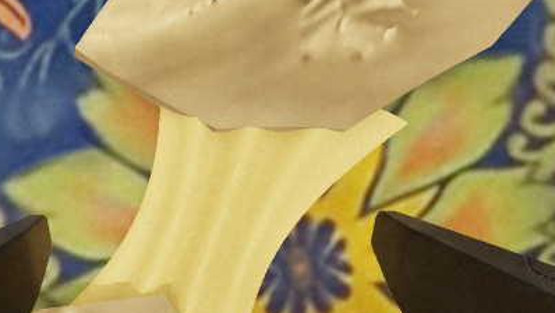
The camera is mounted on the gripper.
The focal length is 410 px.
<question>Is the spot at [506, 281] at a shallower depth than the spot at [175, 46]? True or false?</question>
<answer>True.</answer>
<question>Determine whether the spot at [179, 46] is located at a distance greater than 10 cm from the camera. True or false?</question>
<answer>True.</answer>
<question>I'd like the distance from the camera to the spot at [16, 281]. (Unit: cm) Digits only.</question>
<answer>7.7</answer>
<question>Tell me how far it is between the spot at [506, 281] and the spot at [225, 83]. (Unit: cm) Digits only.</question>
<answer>22.5</answer>
